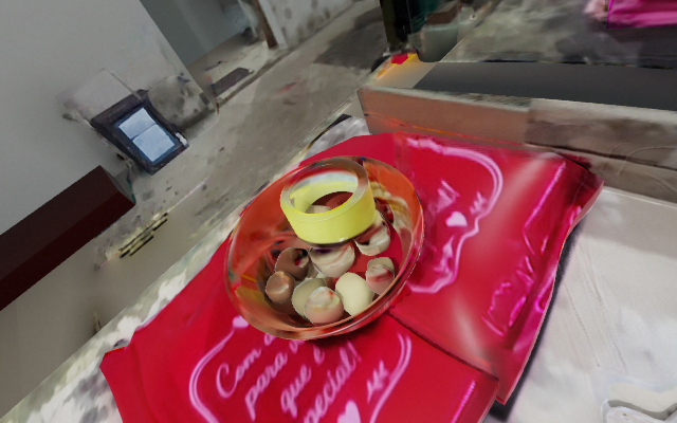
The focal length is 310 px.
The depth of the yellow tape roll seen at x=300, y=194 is 370 millimetres.
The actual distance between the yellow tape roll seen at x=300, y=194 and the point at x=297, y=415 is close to 226 millimetres.
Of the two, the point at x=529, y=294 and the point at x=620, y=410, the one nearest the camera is the point at x=620, y=410.
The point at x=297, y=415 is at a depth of 292 millimetres.
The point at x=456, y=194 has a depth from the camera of 370 millimetres.
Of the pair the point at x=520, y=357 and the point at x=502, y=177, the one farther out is the point at x=502, y=177.
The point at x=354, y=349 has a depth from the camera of 312 millimetres.
